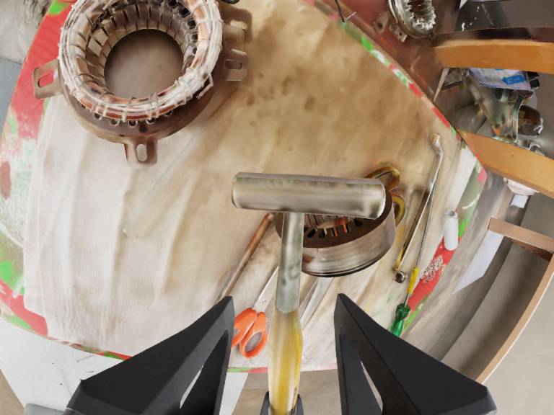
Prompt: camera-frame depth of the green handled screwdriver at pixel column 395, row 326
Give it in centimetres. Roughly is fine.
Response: Approximately 39 centimetres.

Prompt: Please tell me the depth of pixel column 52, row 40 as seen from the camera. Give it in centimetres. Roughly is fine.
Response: About 12 centimetres.

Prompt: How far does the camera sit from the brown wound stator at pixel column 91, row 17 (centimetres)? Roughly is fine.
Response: Its depth is about 8 centimetres.

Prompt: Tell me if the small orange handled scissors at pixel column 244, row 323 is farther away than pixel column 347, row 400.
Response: yes

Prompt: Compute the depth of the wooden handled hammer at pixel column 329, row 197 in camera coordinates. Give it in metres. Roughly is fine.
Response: It's 0.10 metres away.

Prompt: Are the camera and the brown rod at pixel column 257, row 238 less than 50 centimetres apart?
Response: yes

